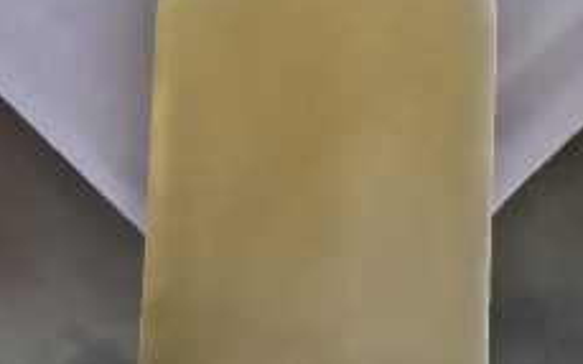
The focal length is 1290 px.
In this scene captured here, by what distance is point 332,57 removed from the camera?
135 mm

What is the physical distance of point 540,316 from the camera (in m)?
0.173

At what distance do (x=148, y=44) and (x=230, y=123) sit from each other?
1.3cm

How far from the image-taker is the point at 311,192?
133mm

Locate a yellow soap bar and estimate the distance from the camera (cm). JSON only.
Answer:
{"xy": [344, 103], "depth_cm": 13.4}

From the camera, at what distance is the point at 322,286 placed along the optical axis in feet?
0.433

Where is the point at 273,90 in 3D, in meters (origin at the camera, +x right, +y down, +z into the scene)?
(-0.002, -0.009, 0.134)

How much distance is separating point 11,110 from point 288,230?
49mm

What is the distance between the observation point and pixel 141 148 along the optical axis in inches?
5.42

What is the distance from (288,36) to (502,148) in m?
0.026

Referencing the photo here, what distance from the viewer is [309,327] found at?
0.431 ft

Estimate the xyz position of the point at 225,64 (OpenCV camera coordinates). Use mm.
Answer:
(-7, -12, 135)

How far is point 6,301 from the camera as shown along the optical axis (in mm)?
168

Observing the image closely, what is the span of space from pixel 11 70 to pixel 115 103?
12mm

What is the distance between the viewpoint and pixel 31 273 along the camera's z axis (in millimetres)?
167
